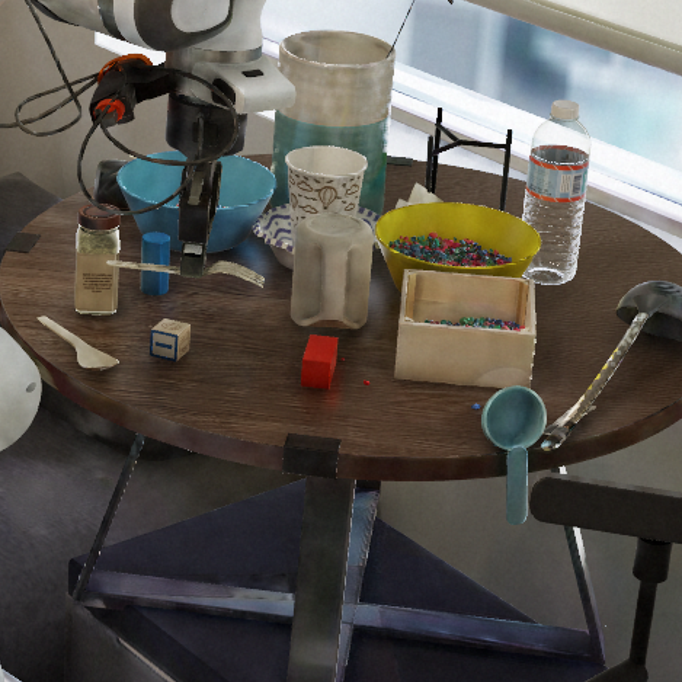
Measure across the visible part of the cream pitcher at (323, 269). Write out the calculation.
True size ≈ 7.8 cm
Opposite edges: (294, 267), (370, 273)
Apparent size = √((370 − 294)² + (273 − 267)²) = 76 px
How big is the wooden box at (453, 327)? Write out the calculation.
True size ≈ 13.3 cm
Opposite edges: (398, 323), (536, 335)
Apparent size = √((536 − 398)² + (335 − 323)²) = 139 px
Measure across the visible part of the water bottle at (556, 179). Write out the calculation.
True size ≈ 18.1 cm
Opposite edges: (545, 284), (563, 119)
Apparent size = √((563 − 545)² + (284 − 119)²) = 166 px
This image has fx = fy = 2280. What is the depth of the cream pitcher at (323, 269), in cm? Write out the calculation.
Depth = focal length × true size / apparent size = 2280 × 7.8 / 76 = 234.0 cm
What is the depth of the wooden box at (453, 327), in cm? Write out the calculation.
Depth = focal length × true size / apparent size = 2280 × 13.3 / 139 = 218.2 cm
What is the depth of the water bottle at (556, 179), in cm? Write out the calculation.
Depth = focal length × true size / apparent size = 2280 × 18.1 / 166 = 248.6 cm
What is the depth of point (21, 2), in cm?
387.0
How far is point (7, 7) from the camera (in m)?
3.905
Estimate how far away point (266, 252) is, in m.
2.489
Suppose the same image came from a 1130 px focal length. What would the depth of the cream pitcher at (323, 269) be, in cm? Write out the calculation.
Depth = focal length × true size / apparent size = 1130 × 7.8 / 76 = 116.0 cm
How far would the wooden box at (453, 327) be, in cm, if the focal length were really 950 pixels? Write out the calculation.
Depth = focal length × true size / apparent size = 950 × 13.3 / 139 = 90.9 cm
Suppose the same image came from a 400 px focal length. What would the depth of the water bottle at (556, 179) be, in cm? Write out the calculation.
Depth = focal length × true size / apparent size = 400 × 18.1 / 166 = 43.6 cm
